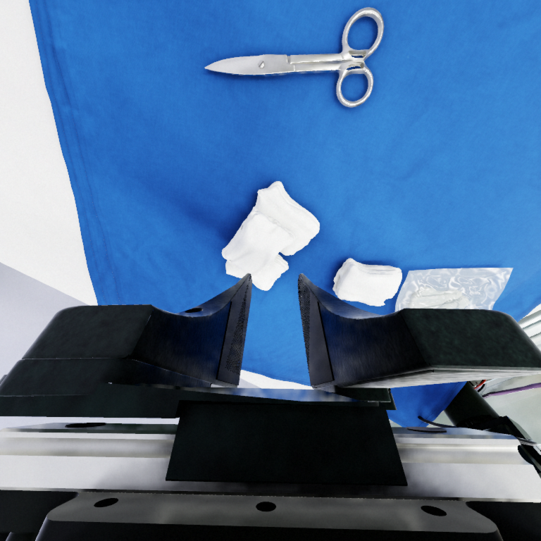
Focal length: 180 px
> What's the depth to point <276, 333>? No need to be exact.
30 centimetres.
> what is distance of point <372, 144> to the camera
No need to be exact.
17 centimetres.
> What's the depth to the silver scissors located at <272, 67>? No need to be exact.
14 centimetres.
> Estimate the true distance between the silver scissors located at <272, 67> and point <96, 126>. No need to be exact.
17 centimetres.
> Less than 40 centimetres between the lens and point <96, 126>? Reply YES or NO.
YES.
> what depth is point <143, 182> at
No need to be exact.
20 centimetres.
